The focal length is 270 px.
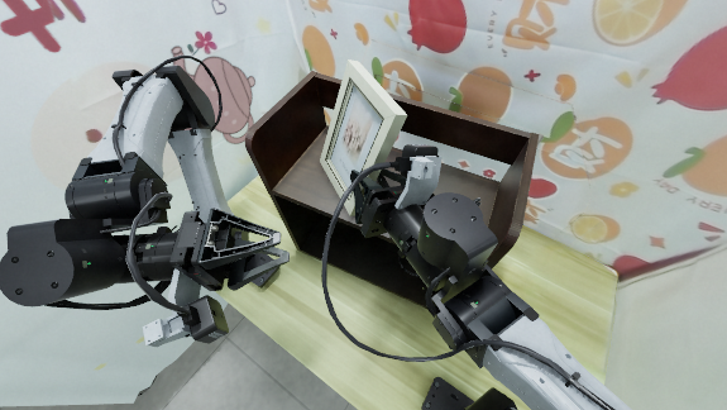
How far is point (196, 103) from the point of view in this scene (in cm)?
49.5

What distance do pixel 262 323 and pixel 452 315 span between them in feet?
1.620

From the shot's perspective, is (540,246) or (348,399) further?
(540,246)

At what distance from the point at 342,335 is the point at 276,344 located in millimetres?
832

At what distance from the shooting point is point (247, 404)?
3.755 ft

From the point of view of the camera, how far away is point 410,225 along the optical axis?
33.9cm

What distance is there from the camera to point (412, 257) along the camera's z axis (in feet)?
1.083

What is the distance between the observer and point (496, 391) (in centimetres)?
41.3

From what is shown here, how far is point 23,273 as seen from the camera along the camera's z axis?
9.48 inches

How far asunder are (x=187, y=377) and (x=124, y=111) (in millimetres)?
1276

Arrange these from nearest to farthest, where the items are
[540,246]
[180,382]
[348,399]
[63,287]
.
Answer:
[63,287] < [348,399] < [540,246] < [180,382]

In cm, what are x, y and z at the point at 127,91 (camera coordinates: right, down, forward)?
(-34.4, -16.5, 42.1)

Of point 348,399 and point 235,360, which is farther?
point 235,360

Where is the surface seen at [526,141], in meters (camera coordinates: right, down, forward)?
(0.252, -0.097, 0.410)

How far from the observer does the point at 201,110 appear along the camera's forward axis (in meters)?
0.509

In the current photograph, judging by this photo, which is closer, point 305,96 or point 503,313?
point 503,313

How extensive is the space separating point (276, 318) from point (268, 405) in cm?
79.0

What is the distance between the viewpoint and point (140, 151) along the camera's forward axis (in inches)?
13.99

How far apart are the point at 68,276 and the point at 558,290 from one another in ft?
2.767

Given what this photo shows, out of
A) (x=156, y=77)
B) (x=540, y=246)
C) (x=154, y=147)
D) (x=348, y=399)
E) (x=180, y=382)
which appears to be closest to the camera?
(x=154, y=147)

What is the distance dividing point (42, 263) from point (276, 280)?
1.520ft

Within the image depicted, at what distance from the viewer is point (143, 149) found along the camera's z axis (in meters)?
0.361

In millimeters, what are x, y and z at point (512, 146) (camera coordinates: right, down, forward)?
(239, -93, 427)
